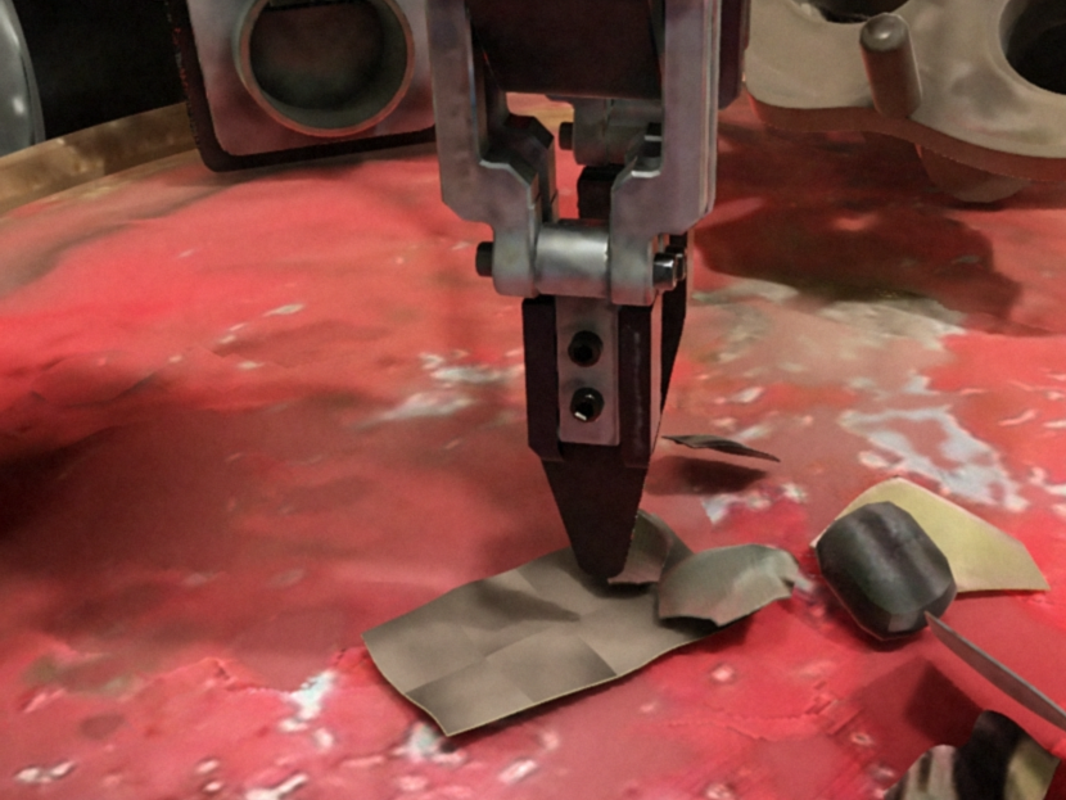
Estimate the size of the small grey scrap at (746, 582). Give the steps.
Physical size ≈ 2.6 cm
Opposite edges: (657, 594), (796, 576)
Apparent size = √((796 − 657)² + (594 − 576)²) = 140 px
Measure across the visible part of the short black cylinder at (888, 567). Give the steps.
Physical size ≈ 2.1 cm
Opposite edges: (842, 604), (929, 537)
Apparent size = √((929 − 842)² + (604 − 537)²) = 110 px
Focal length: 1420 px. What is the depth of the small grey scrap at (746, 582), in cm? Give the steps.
Distance from the camera = focal length × physical size / apparent size = 1420 × 2.6 / 140 = 26.4 cm
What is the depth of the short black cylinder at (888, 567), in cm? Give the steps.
Distance from the camera = focal length × physical size / apparent size = 1420 × 2.1 / 110 = 27.1 cm
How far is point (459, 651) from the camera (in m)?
0.256
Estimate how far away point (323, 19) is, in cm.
49.2
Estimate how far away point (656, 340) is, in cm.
22.5
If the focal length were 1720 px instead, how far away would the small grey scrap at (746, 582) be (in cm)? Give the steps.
Distance from the camera = focal length × physical size / apparent size = 1720 × 2.6 / 140 = 31.9 cm
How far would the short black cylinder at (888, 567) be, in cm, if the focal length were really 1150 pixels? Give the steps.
Distance from the camera = focal length × physical size / apparent size = 1150 × 2.1 / 110 = 22.0 cm
